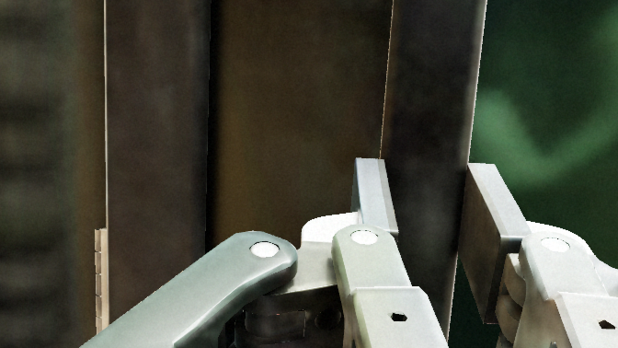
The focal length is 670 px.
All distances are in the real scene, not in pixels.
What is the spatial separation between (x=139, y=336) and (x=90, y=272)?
163 mm

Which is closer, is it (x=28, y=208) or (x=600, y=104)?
(x=28, y=208)

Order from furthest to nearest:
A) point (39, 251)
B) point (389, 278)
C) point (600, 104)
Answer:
point (600, 104) > point (39, 251) > point (389, 278)

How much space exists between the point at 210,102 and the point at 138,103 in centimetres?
2.4

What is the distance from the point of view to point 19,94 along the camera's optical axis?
0.823ft

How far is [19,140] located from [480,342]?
29.2cm

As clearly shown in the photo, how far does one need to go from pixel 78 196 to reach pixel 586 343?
0.641 feet

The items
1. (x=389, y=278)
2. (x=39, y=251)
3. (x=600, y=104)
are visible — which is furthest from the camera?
(x=600, y=104)

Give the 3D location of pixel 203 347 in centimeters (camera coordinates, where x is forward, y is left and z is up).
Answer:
(10.2, 1.6, -2.7)

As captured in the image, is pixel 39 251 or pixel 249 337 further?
pixel 39 251

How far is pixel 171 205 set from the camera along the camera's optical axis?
0.742 feet

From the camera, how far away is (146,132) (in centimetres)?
22.5

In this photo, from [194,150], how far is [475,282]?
109 millimetres

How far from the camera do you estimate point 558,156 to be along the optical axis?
0.393 metres

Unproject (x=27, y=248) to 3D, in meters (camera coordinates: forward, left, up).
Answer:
(0.259, 0.110, -0.029)

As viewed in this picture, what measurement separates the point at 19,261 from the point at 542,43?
0.964 ft

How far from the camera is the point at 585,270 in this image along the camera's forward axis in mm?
118

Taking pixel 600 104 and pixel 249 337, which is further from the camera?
pixel 600 104

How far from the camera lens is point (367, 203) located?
5.65 inches

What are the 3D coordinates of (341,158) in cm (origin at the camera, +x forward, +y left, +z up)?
(22.2, -1.1, 0.5)

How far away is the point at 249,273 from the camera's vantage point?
0.367ft

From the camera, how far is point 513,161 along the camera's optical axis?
15.62 inches

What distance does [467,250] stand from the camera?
0.159m
